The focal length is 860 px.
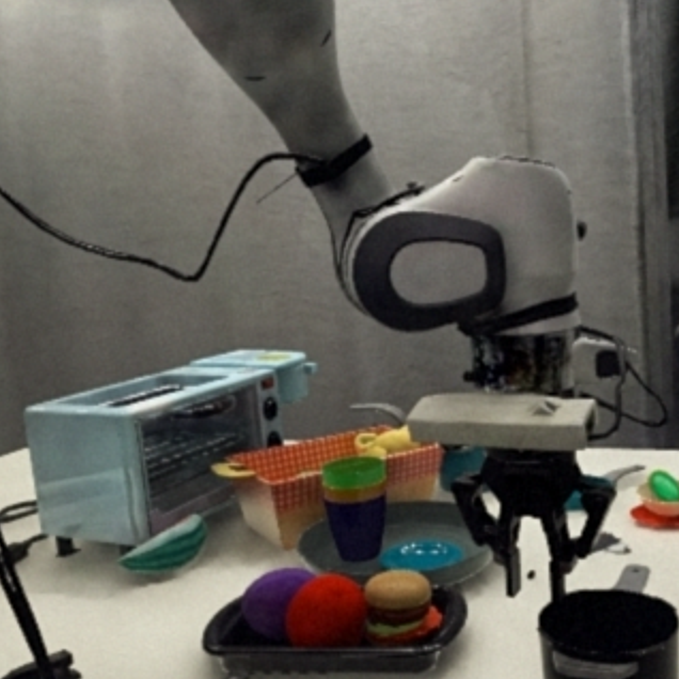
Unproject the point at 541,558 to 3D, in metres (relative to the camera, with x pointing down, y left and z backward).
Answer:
(0.264, -0.245, -1.003)

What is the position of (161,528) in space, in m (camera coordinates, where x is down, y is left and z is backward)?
(0.244, 0.224, -1.132)

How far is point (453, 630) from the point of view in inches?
30.76

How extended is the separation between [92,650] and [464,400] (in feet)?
1.712

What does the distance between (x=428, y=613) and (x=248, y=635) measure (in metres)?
0.193

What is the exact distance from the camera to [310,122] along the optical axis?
69.0cm

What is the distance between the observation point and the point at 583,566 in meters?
0.964

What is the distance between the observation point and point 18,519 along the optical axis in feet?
4.562

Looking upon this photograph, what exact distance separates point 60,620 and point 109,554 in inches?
7.86

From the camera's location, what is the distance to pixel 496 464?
0.683 m

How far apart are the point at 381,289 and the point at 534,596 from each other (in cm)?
47.0

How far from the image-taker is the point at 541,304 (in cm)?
61.8

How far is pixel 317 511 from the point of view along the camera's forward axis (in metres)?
1.125

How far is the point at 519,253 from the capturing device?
612mm
